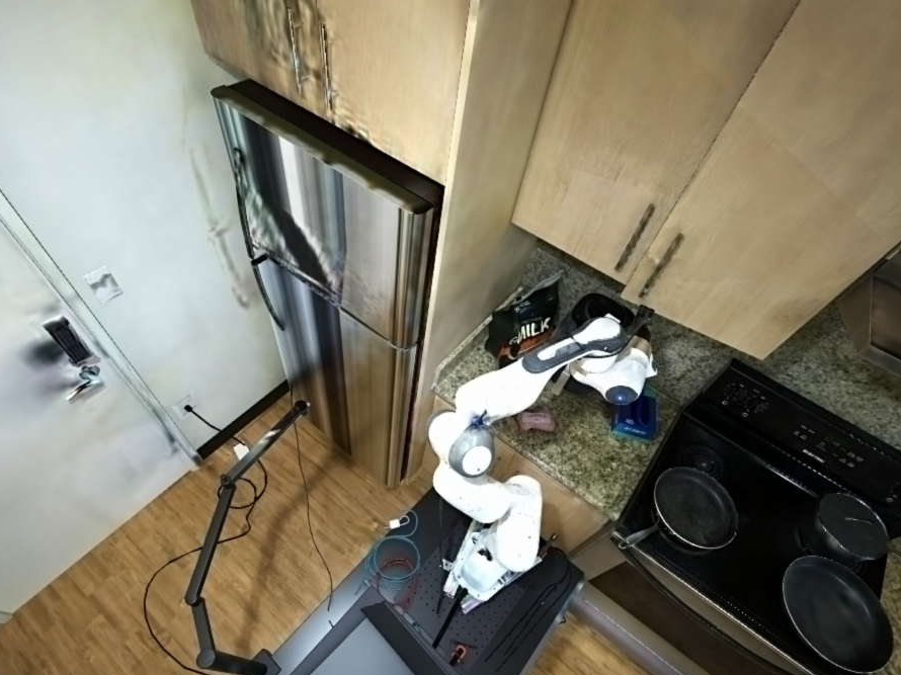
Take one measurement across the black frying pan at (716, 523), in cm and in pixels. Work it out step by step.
Physical size ≈ 25.1 cm
Edge pixels: (678, 466), (678, 539)
Size in the image = 539 − 466 = 73 px
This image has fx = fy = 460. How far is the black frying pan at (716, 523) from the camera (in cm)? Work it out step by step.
Depth = focal length × physical size / size in the image = 460 × 25.1 / 73 = 158.2 cm
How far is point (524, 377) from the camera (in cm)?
102.7
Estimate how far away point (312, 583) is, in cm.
219.9
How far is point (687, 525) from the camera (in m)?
1.502
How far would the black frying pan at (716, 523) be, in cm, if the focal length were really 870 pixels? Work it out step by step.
Depth = focal length × physical size / size in the image = 870 × 25.1 / 73 = 299.1 cm
